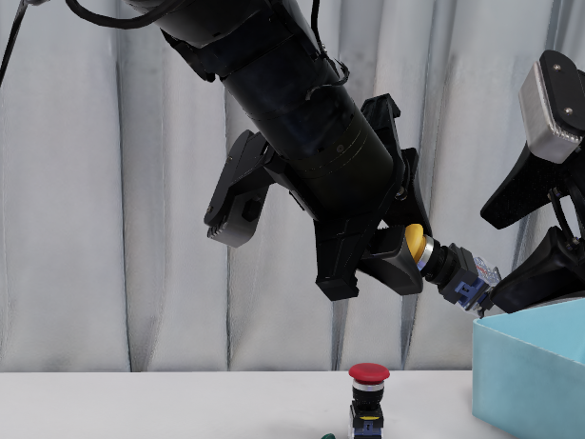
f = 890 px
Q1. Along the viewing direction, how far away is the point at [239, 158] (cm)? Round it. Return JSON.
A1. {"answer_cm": 59}

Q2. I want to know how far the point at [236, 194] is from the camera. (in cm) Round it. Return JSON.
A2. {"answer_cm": 58}

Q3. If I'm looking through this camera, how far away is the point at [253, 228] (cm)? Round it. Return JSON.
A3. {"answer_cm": 58}

